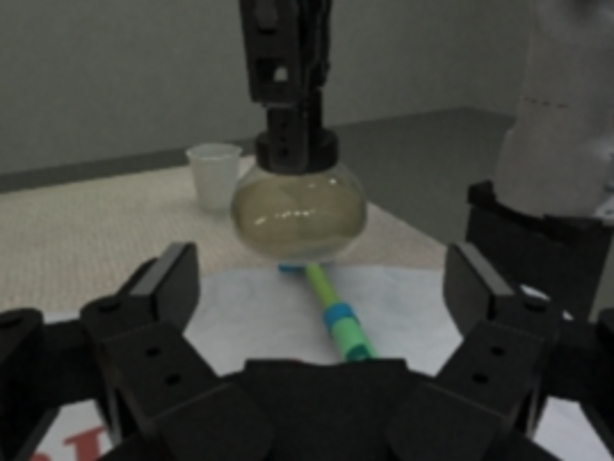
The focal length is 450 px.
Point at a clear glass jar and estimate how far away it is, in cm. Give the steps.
Location: (311, 215)
Edge pixels: (230, 203), (362, 190)
Size in the image = √((362 − 230)² + (203 − 190)²) = 133 px
True size ≈ 8.6 cm
Depth = focal length × true size / size in the image = 450 × 8.6 / 133 = 29.1 cm
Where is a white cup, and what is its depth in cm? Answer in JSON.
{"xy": [215, 172], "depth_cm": 58.8}
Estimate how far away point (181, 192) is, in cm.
69.5
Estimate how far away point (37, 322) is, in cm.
9.5
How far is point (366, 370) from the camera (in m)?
0.083
